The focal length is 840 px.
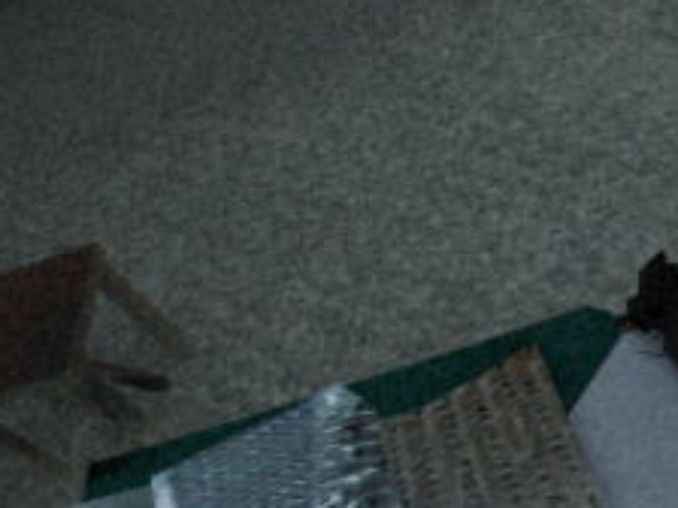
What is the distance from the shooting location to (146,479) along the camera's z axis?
3.048ft

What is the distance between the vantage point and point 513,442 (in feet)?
2.45

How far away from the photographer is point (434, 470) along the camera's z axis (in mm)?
767

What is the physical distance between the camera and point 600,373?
0.77m

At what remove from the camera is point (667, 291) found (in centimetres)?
74.7

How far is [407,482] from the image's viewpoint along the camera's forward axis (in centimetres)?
77.2

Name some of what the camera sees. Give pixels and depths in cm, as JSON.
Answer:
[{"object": "brown board", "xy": [485, 461], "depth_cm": 74.9}]

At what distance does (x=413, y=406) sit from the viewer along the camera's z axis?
32.94 inches

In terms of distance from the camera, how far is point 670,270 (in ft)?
2.45
